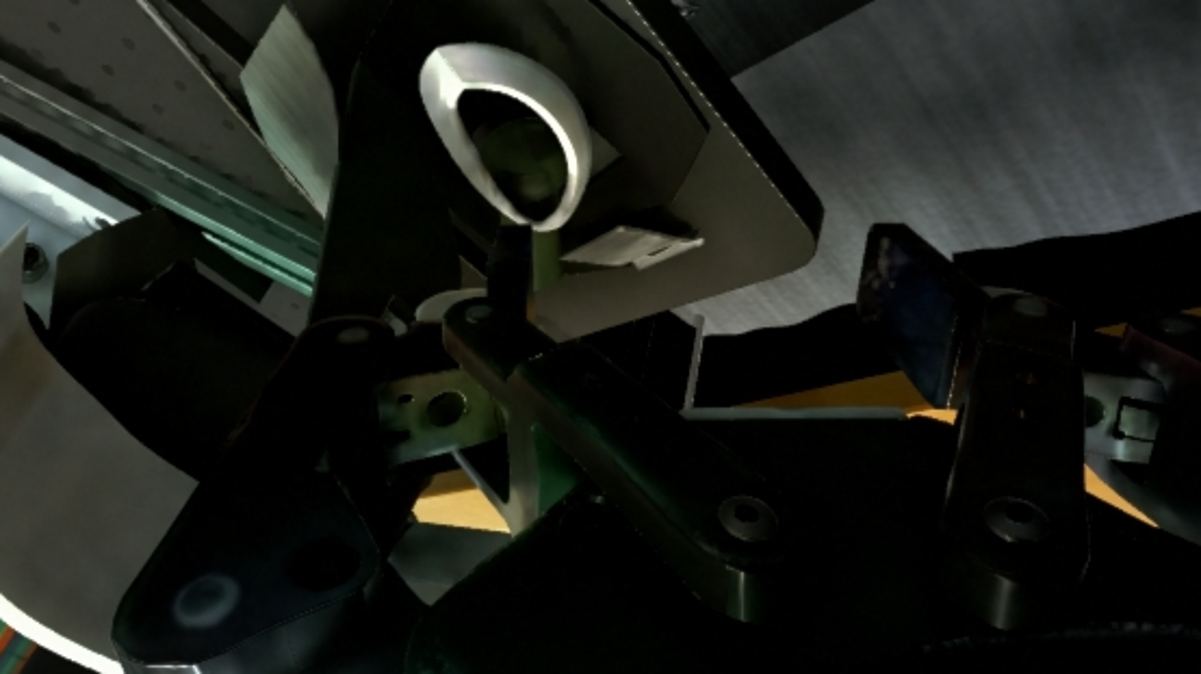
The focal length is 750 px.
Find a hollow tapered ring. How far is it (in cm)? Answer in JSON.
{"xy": [556, 148], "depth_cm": 30.5}
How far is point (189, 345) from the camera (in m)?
0.211
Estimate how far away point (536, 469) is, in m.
0.097
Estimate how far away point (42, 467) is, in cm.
15.9
